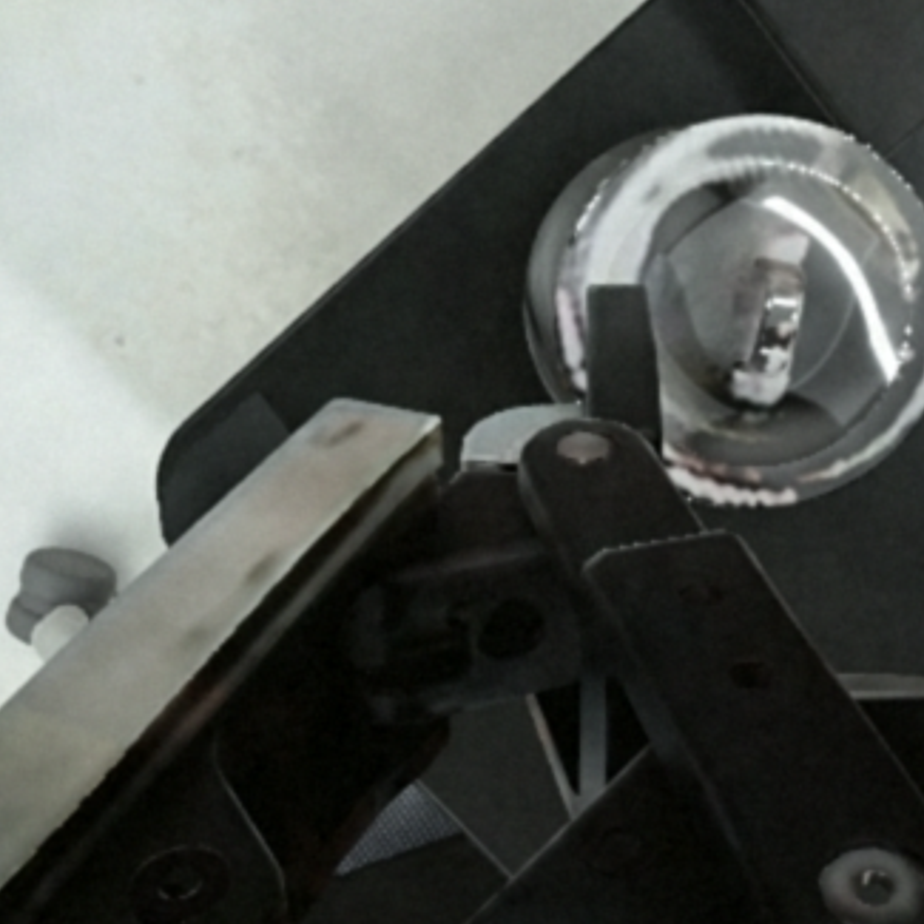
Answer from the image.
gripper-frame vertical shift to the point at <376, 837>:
down: 29.1cm
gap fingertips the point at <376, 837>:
38.5cm
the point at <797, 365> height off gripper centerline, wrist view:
down: 0.9cm
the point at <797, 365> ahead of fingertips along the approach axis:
1.6cm
